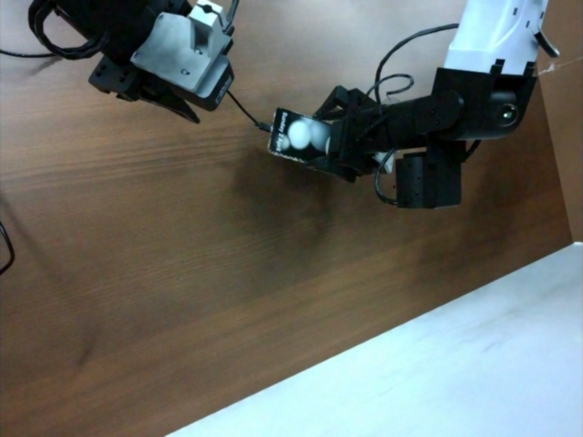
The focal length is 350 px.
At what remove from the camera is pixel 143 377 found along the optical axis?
1.669 ft

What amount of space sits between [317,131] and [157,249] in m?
0.300

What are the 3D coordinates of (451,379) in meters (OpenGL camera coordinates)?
(0.220, -0.222, -0.486)

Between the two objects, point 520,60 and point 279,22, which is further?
point 279,22

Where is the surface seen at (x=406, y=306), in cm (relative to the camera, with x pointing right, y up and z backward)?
(22.5, -17.1, -68.8)

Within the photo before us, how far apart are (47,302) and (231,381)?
28.6 cm

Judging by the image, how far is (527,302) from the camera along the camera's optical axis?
0.647 meters

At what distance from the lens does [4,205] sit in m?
0.449

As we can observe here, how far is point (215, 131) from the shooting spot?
55.1 centimetres

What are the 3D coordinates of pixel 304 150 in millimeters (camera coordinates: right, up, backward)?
(19, 104, -540)

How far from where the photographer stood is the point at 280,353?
0.588 m

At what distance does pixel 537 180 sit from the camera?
0.837m

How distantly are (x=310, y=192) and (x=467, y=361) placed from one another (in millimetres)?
354

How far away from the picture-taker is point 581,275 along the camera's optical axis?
0.700 m

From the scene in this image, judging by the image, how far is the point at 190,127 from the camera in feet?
1.760

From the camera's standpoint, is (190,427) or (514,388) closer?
(514,388)

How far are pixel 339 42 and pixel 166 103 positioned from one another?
1.402 ft

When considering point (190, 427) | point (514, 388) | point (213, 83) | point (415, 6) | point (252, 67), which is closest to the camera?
point (213, 83)

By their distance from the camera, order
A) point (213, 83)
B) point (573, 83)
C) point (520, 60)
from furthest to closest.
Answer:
point (573, 83) > point (520, 60) > point (213, 83)

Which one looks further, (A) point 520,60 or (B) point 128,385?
(B) point 128,385

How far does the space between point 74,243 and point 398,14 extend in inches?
27.43

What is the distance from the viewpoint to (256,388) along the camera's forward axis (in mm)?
572

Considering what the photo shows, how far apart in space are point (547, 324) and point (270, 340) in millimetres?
444
